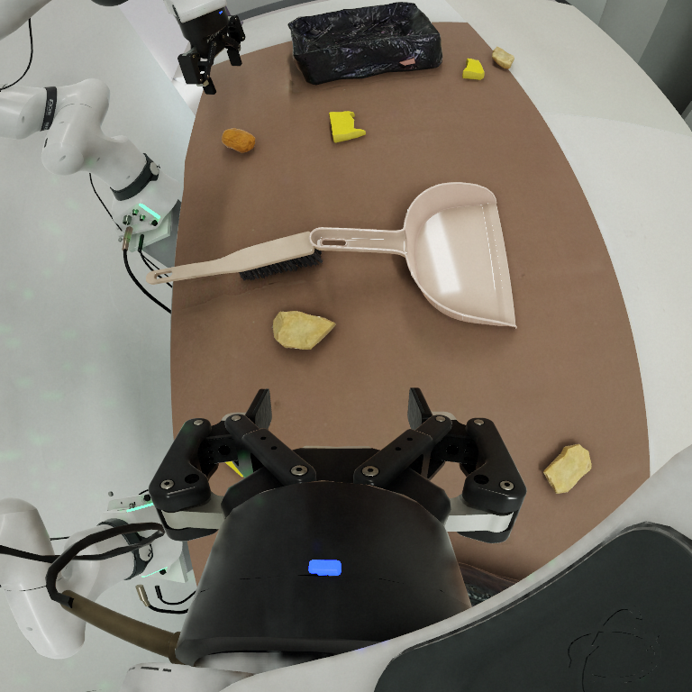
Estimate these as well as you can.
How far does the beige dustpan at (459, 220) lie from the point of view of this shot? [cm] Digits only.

49.6

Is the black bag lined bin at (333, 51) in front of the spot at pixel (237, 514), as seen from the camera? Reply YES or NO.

NO.

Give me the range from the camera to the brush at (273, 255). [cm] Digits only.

47.5

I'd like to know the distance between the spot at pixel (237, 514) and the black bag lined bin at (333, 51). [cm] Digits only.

81.5

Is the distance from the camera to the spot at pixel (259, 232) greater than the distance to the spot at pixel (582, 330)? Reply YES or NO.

YES.

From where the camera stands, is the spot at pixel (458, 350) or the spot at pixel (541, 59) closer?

spot at pixel (458, 350)

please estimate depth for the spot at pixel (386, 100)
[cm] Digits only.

57.6

